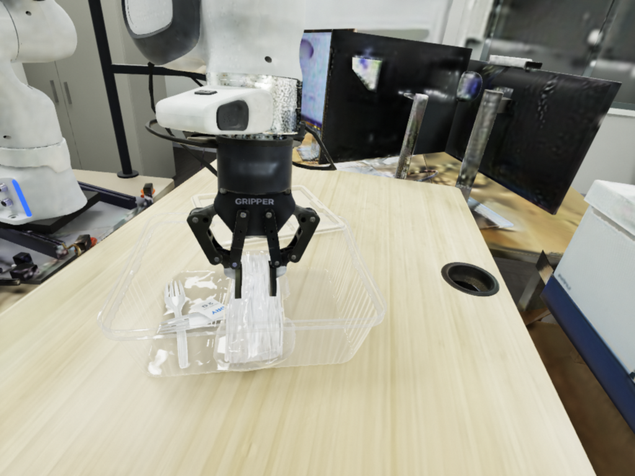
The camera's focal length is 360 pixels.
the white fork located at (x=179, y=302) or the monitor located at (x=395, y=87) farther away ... the monitor
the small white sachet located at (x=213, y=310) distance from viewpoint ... 46.3 centimetres
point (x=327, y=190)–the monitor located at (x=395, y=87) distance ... 39.5 centimetres
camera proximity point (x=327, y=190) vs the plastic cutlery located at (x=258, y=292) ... the plastic cutlery located at (x=258, y=292)
